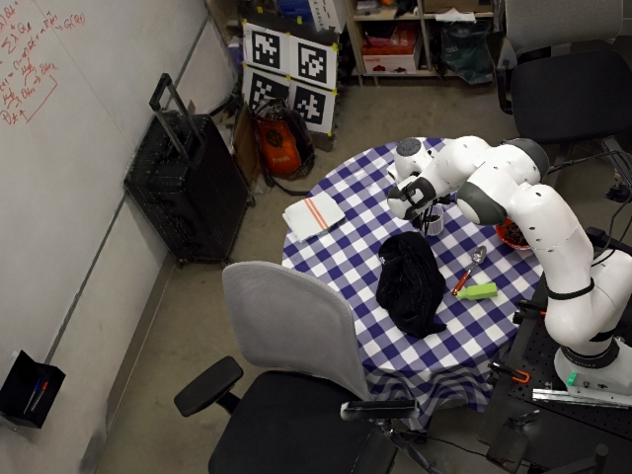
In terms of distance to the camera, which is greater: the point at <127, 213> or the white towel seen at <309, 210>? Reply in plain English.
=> Probably the point at <127, 213>.
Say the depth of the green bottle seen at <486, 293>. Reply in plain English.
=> The depth is 2.22 m.
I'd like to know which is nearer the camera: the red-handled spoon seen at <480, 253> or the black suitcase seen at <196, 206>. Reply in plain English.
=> That would be the red-handled spoon.
